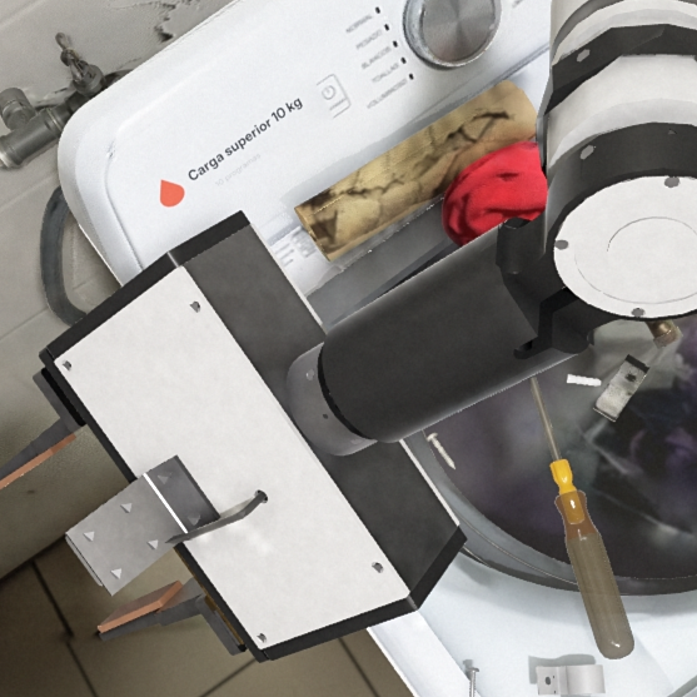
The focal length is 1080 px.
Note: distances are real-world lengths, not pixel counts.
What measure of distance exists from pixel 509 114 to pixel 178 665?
1.166 metres

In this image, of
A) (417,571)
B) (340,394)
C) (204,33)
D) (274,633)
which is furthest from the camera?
(204,33)

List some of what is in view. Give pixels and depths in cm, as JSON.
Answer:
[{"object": "screwdriver", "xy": [620, 643], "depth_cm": 66.9}, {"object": "grey hose", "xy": [50, 270], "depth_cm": 91.6}, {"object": "clamp", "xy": [557, 676], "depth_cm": 68.5}]

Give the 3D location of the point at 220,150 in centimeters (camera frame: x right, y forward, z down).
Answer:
(-9.0, 75.8, -13.9)

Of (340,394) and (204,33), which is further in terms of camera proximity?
(204,33)

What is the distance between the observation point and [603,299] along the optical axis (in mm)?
295

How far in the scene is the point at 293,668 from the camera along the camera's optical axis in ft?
5.373

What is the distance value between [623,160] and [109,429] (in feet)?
0.695

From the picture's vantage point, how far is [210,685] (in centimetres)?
164.9

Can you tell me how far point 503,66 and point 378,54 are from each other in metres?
0.112

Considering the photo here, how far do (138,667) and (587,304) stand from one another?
4.985 feet

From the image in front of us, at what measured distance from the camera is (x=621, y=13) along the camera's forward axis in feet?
0.996

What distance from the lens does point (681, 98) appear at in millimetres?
276

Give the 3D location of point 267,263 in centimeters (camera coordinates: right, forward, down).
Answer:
(-2.8, 37.1, -2.9)

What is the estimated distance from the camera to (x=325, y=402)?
340 mm

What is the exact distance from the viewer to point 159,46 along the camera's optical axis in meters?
1.021

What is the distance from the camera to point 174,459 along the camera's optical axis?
37.6 centimetres

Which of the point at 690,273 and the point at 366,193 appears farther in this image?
the point at 366,193
